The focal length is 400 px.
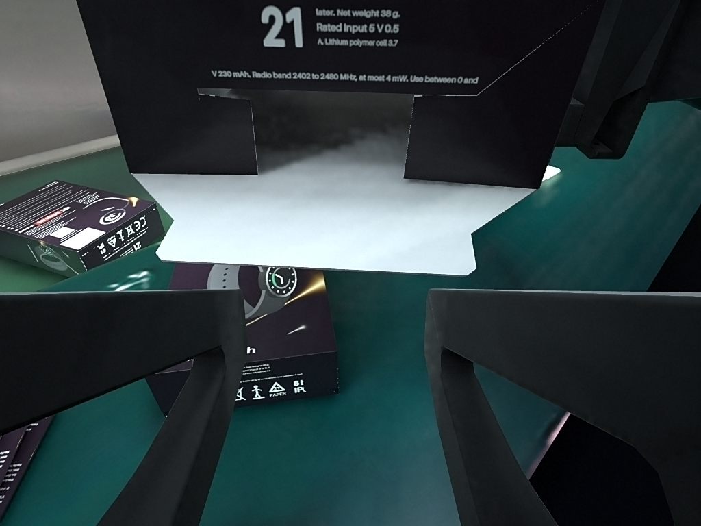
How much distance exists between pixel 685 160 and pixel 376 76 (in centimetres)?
63.7

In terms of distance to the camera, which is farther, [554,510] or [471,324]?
[554,510]

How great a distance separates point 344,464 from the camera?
212mm

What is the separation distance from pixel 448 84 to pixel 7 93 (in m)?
0.83

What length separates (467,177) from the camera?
0.312 feet

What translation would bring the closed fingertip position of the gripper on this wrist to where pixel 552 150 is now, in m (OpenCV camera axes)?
(0.048, -0.037, 0.005)

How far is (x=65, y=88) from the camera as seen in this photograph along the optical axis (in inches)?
27.17

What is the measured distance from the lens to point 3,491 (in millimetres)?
196

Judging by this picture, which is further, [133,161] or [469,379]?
[133,161]

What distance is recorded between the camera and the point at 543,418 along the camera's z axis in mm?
234

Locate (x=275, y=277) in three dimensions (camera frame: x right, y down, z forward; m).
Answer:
(-0.050, 0.009, 0.268)

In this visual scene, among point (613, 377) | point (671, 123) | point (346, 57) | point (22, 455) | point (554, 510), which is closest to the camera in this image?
point (613, 377)

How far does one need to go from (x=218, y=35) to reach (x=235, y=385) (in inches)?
2.74

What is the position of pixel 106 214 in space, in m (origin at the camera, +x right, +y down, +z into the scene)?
(-0.258, -0.052, 0.424)

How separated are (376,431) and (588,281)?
0.23 meters

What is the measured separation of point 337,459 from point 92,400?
15.2cm

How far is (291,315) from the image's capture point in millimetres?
240

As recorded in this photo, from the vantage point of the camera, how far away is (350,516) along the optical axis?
19.2 centimetres

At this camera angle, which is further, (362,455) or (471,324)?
(362,455)

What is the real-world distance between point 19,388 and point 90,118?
88.3 centimetres

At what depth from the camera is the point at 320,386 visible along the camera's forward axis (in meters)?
0.24

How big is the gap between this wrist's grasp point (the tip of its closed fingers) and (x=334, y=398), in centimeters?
17.4

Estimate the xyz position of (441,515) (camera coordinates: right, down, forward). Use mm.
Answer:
(44, 121, 193)

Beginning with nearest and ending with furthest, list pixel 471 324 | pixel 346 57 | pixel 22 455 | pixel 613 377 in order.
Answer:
pixel 613 377, pixel 471 324, pixel 346 57, pixel 22 455

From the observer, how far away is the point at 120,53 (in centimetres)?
8.4

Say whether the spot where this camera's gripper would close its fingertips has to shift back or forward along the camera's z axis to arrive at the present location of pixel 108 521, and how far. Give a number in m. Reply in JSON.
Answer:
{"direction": "back", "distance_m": 0.032}

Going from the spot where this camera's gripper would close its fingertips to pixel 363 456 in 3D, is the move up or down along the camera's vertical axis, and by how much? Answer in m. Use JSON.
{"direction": "down", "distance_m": 0.092}
